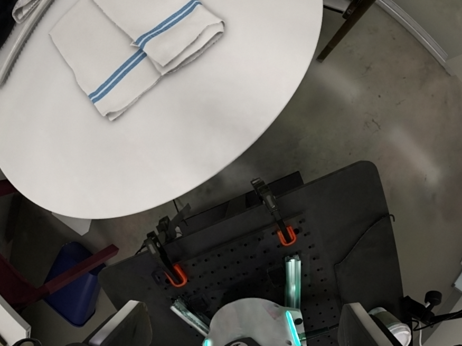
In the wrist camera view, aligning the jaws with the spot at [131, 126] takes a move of 8 in to the left and 6 in up.
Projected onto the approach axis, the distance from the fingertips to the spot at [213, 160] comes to 12 in.
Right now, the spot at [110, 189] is 16 in from the gripper tips.
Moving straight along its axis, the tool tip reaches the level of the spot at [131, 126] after 11 in.
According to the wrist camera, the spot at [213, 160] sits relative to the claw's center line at 4 in up.
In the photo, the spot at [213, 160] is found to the left of the gripper.
